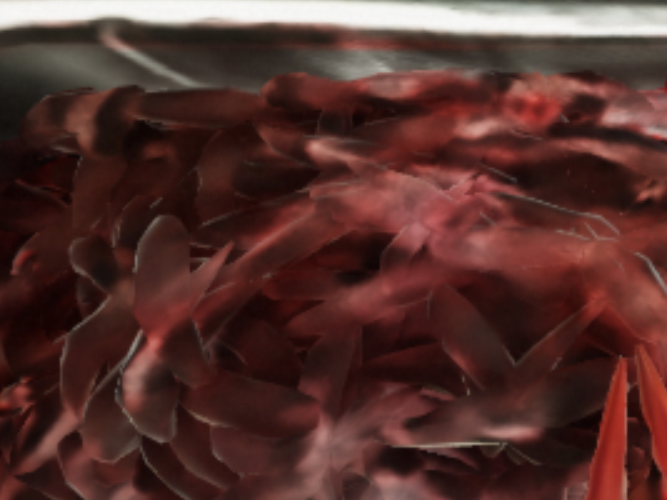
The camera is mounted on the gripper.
In the real scene, the spot at pixel (418, 423) and the spot at pixel (365, 171) are separated by 5.3 centimeters, point to point.
Seen from the camera, of the spot at pixel (418, 423) and the spot at pixel (156, 136) the further one is the spot at pixel (156, 136).
From the lens, the spot at pixel (233, 36) is about 13.9 centimeters away.
